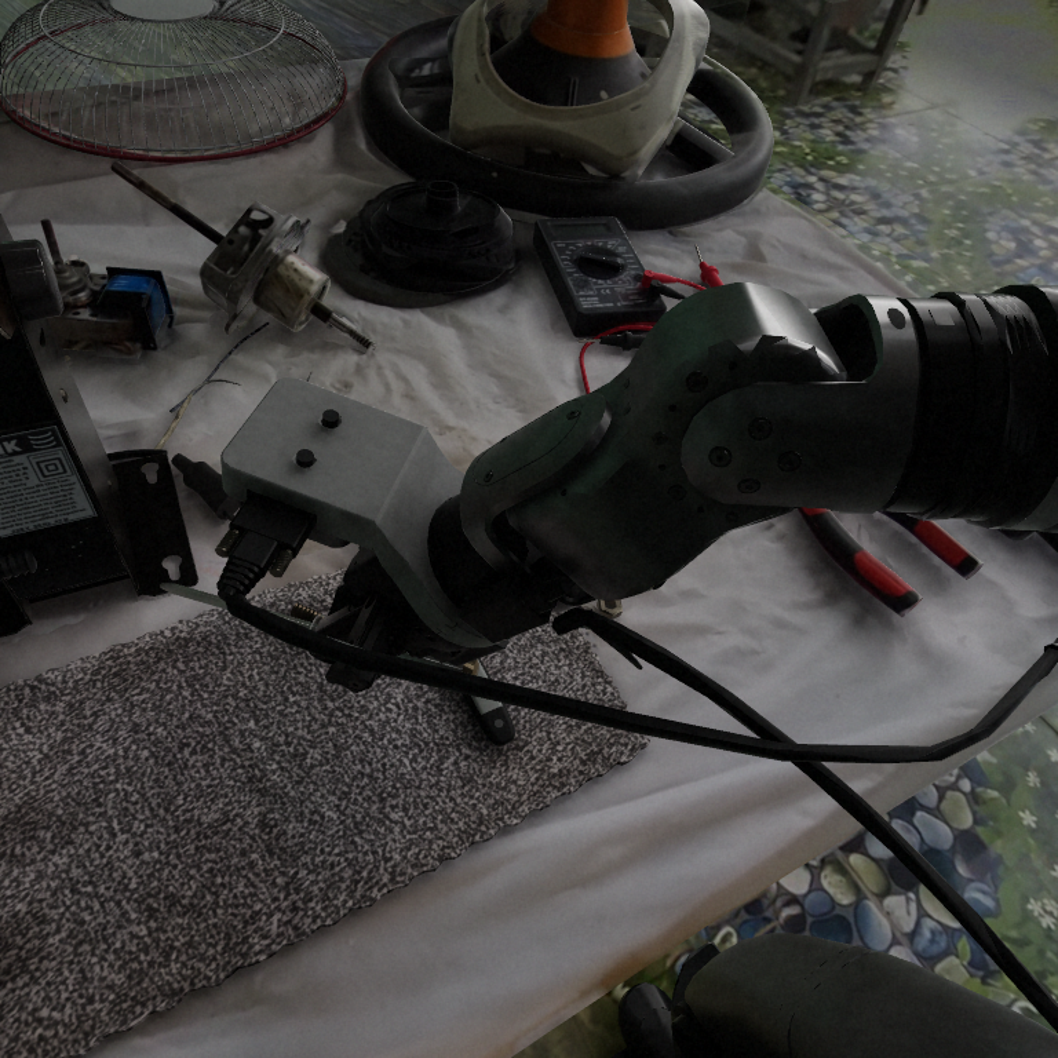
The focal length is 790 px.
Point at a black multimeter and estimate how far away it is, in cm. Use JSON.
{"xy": [615, 292], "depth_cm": 60.4}
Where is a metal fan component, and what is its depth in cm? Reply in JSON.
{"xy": [250, 267], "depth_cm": 51.6}
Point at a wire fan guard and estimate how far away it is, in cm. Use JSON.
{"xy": [124, 7], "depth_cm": 71.4}
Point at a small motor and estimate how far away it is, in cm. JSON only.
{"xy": [128, 328], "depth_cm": 51.7}
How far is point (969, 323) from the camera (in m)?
0.194
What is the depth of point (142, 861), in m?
0.338
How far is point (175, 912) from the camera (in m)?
0.327
